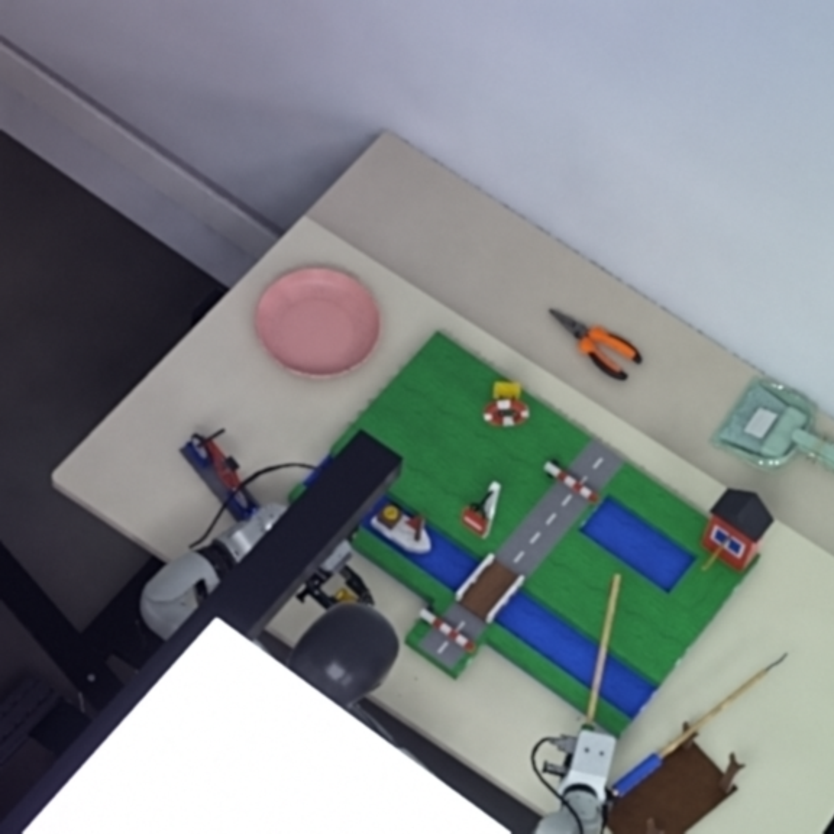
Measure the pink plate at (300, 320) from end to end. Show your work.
True span ≈ 18.9 cm
Endpoints: (254, 323), (380, 323)
Span in the image = 380 − 254 = 126 px
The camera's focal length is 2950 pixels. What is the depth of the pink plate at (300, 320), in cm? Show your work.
Distance = focal length × true span / span in the image = 2950 × 18.9 / 126 = 442.5 cm
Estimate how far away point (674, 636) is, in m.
4.248
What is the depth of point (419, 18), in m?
4.384
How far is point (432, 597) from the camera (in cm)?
422.7
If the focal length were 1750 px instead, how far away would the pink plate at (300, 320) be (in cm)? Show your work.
Distance = focal length × true span / span in the image = 1750 × 18.9 / 126 = 262.5 cm
